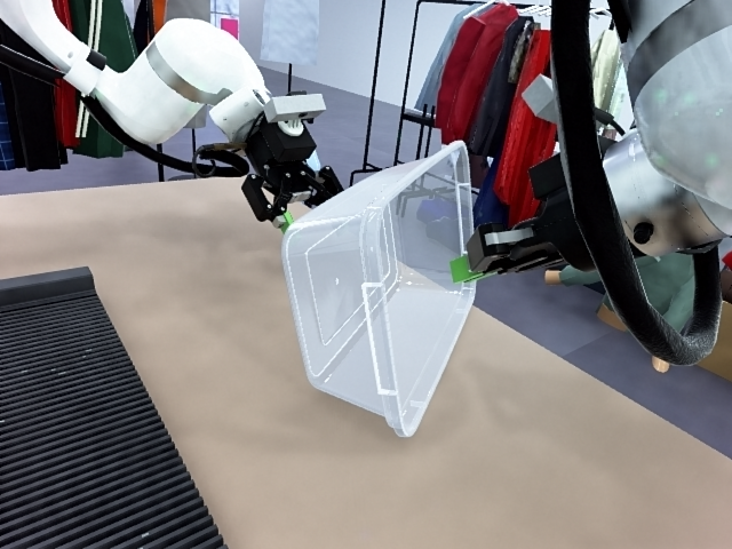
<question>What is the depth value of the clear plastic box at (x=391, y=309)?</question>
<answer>63.5 cm</answer>
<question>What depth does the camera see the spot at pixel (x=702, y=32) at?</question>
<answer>21.7 cm</answer>
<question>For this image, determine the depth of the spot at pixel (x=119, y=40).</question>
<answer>182.4 cm</answer>
